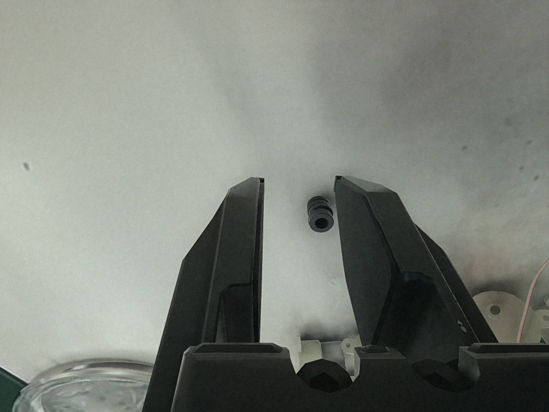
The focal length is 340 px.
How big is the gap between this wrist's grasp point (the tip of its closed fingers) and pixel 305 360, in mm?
110

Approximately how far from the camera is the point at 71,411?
23.9cm

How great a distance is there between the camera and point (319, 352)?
0.179 meters

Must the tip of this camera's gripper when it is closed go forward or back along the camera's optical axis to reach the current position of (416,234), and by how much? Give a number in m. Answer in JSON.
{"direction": "back", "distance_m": 0.043}

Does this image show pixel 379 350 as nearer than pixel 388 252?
Yes

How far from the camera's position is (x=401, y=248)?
0.207 feet

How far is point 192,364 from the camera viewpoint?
0.096 ft

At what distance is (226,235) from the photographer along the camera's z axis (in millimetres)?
68

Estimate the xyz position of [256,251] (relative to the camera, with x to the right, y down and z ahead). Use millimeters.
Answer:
(-4, 9, 65)

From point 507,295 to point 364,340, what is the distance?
0.124 metres

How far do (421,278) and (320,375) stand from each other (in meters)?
0.035

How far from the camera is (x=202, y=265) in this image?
2.74 inches

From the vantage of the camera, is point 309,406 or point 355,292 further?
point 355,292

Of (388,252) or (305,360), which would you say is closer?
(388,252)

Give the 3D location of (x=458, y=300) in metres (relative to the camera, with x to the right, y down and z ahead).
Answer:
(0.033, 0.017, 0.062)

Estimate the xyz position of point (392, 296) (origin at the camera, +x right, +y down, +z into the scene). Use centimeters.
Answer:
(2.2, 1.6, 6.2)

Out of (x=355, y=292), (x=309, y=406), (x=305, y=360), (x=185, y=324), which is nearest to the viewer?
(x=309, y=406)

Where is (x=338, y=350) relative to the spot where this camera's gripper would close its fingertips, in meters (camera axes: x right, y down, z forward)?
(0.025, 0.084, 0.073)

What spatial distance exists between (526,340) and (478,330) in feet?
0.420

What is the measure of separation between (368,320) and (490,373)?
46 mm

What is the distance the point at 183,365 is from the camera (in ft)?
0.098

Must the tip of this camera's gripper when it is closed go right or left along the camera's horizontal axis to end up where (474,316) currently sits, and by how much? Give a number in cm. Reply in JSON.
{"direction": "right", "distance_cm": 2.6}

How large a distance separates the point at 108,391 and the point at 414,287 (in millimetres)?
236

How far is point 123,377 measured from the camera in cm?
19.4

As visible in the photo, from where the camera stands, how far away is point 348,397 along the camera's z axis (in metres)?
0.027

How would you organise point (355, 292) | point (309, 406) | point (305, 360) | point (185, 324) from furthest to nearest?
point (305, 360)
point (355, 292)
point (185, 324)
point (309, 406)

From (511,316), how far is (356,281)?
120mm
